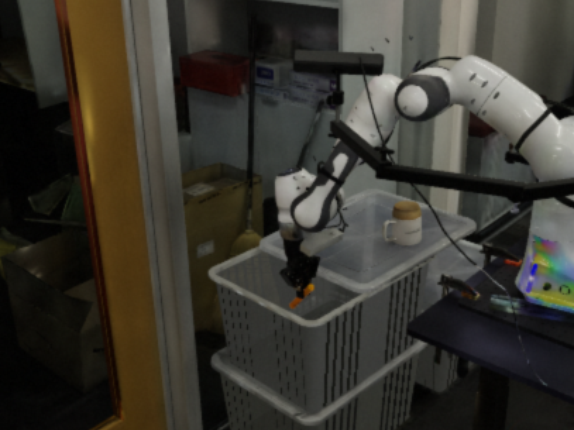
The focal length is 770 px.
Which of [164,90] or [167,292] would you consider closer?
[164,90]

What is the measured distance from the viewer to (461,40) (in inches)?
113.73

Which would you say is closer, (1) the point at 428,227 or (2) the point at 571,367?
(2) the point at 571,367

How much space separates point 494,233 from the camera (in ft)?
12.433

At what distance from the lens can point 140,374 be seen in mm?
2203

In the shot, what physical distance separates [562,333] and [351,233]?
2.907 feet

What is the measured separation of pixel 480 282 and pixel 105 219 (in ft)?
3.132

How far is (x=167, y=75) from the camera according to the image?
187.5 cm

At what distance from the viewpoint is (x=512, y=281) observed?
6.147ft

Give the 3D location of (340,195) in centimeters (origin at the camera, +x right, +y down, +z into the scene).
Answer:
(13.5, -5.0, 194.1)

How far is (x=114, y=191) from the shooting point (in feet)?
6.425

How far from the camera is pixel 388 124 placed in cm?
179.0

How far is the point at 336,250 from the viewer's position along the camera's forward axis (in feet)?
7.677

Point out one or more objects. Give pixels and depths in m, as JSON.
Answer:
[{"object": "white mug", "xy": [404, 224], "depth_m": 2.314}]

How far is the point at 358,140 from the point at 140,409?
48.01 inches

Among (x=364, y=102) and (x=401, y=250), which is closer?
(x=364, y=102)

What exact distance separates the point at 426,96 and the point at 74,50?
2.647ft

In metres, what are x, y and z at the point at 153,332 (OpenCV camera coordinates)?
(-0.385, 0.336, 2.198)
